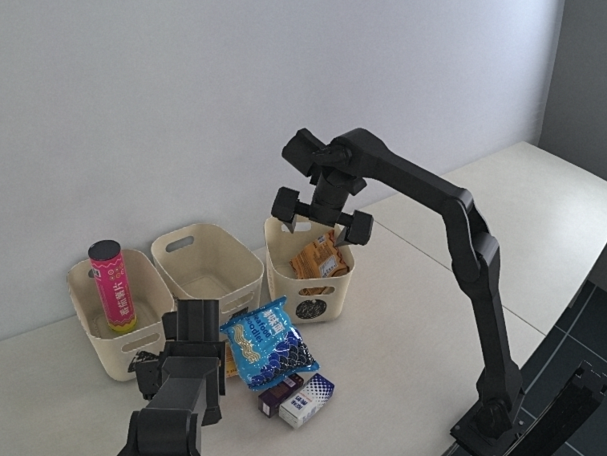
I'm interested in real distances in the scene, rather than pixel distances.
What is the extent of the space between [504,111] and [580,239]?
0.81 meters

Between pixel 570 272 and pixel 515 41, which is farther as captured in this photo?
pixel 515 41

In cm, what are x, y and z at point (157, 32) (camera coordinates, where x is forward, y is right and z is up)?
(70.4, -27.6, 37.5)

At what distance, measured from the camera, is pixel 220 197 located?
99.9cm

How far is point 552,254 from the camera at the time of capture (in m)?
1.22

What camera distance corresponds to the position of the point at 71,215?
0.77 metres

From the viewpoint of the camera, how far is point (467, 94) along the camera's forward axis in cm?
153.3

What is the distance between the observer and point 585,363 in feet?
0.84

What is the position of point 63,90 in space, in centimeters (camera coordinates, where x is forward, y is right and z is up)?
(64.1, -43.4, 24.9)

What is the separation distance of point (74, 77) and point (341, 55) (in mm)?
670

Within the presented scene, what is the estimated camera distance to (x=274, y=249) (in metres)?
1.07

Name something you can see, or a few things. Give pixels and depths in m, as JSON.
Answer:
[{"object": "pink chip can", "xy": [115, 274], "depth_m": 0.751}, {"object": "blue instant noodle bag", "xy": [282, 348], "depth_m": 0.749}, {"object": "purple drink carton", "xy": [273, 393], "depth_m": 0.710}]

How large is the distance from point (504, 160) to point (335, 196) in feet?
4.99

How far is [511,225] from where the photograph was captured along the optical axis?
135.4 centimetres

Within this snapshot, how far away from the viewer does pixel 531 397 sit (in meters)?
1.60

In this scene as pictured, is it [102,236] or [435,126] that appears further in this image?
[435,126]

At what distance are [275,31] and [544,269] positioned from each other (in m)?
1.03

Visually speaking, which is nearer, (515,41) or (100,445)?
(100,445)
